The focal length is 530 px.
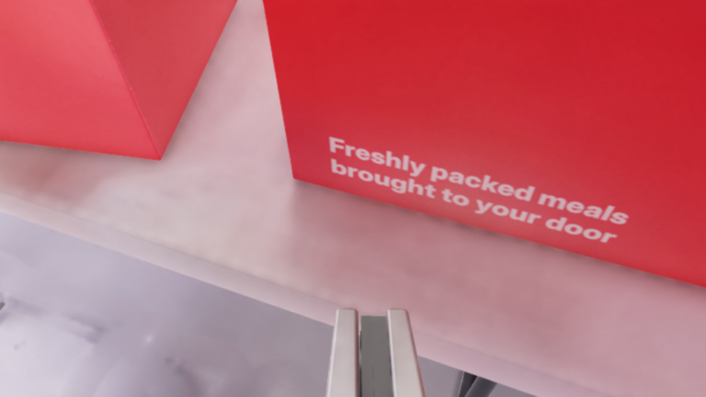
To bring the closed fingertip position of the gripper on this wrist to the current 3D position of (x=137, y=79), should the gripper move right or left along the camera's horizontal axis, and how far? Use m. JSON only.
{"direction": "left", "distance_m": 0.152}

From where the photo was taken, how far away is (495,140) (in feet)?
1.02

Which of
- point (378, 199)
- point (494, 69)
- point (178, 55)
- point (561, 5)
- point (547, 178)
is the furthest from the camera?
point (178, 55)

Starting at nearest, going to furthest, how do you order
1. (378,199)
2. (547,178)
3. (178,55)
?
(547,178)
(378,199)
(178,55)

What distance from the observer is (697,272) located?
344mm

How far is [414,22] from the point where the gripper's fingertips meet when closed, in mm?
202

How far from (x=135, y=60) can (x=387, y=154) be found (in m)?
0.18

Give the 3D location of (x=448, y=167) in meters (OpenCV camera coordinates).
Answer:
(0.061, -0.020, 0.341)

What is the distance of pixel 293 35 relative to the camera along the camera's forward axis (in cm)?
29.6

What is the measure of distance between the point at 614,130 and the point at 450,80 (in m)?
0.09

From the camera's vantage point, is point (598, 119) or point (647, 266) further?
point (647, 266)

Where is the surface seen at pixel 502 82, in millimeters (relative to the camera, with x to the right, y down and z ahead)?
(78, -61, 277)

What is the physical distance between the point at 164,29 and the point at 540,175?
28.6 cm

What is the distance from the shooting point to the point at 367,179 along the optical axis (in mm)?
377

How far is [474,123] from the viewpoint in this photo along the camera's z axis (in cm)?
30.5

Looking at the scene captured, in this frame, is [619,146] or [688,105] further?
[619,146]

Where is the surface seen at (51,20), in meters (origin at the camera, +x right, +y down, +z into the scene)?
(-0.179, -0.106, 0.317)

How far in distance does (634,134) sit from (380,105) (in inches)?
5.45

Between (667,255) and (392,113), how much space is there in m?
0.20

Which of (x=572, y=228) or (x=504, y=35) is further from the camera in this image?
(x=572, y=228)

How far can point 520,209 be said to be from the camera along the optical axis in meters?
0.35

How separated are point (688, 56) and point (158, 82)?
1.098ft

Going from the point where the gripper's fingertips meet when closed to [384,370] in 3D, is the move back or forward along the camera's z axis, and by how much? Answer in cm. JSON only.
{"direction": "back", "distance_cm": 1.9}

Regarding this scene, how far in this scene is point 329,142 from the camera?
359 millimetres

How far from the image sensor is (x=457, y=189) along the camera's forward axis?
355mm

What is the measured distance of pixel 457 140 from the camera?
32.0 centimetres

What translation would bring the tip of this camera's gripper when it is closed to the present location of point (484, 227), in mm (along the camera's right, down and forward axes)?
(90, -13, 271)
